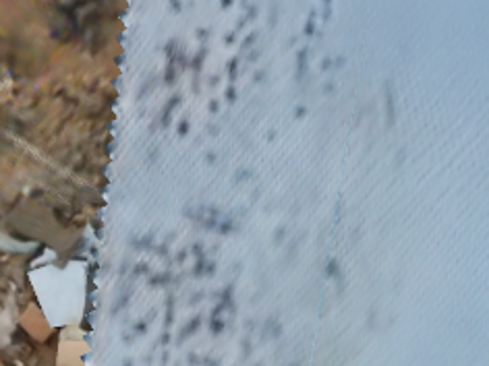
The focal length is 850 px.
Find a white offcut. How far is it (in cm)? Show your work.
Location: (52, 292)
Edges: (58, 262), (77, 318)
Span in pixels = sqrt((77 - 58)^2 + (318 - 262)^2) = 59 px
Actual span: about 7.2 cm
Distance from the camera = focal length * actual span / span in pixels = 850 * 7.2 / 59 = 103.7 cm
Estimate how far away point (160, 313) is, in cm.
15.2
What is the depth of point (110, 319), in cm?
15.3
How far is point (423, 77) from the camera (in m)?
0.142
